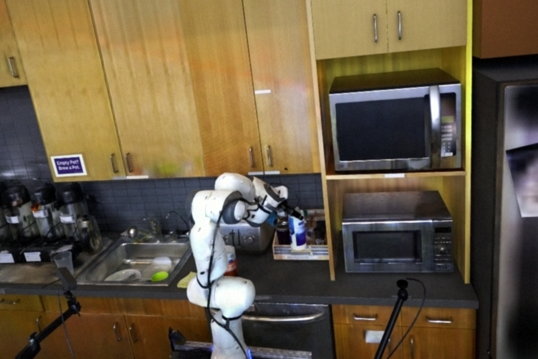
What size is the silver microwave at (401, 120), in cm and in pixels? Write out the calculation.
Physical size ≈ 50.7 cm
Endpoints: (331, 125), (461, 116)
Size in the image = √((461 - 331)² + (125 - 116)²) = 130 px
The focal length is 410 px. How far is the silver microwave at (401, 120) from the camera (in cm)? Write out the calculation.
Distance = focal length × physical size / size in the image = 410 × 50.7 / 130 = 159.9 cm
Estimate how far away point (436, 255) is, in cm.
182.8
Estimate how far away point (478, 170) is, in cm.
160.4
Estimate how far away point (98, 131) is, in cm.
214.7
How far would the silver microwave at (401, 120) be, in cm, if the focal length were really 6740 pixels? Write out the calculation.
Distance = focal length × physical size / size in the image = 6740 × 50.7 / 130 = 2628.6 cm
